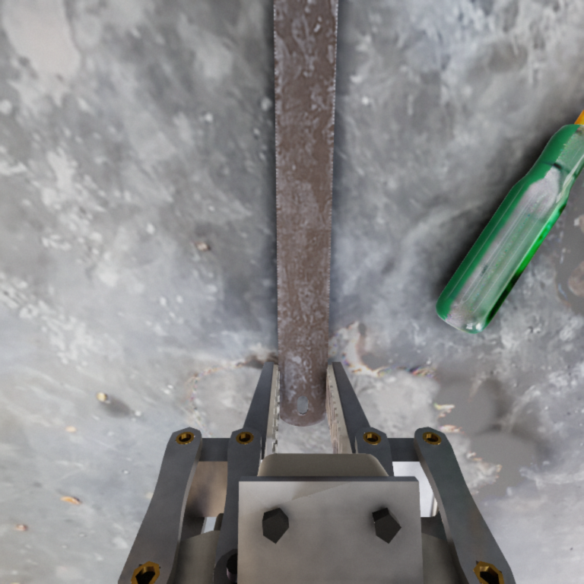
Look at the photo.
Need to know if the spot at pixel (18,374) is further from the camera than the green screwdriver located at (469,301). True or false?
True
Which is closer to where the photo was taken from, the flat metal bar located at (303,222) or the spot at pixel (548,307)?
flat metal bar located at (303,222)
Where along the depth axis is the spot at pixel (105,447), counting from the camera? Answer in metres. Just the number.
0.207
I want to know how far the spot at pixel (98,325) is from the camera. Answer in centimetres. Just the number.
18.5
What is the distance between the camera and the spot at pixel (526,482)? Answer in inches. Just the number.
8.4
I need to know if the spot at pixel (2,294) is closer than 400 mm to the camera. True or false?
True
